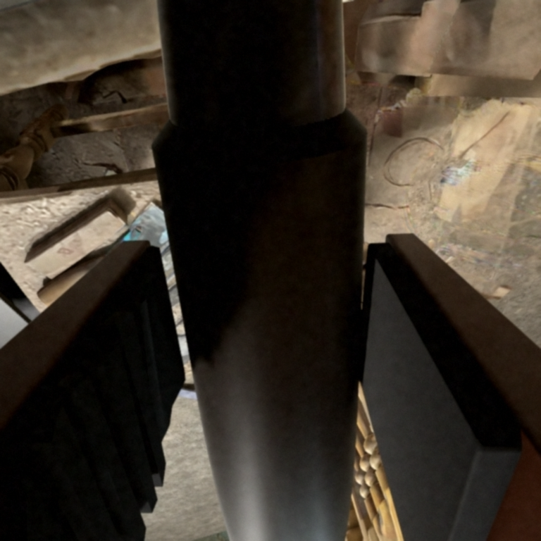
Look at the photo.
**Question:** Where is the pale beige block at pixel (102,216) left-right relative to the gripper fingers, and how far? Use millimeters.
**Answer:** Best guess: 204 mm to the left.

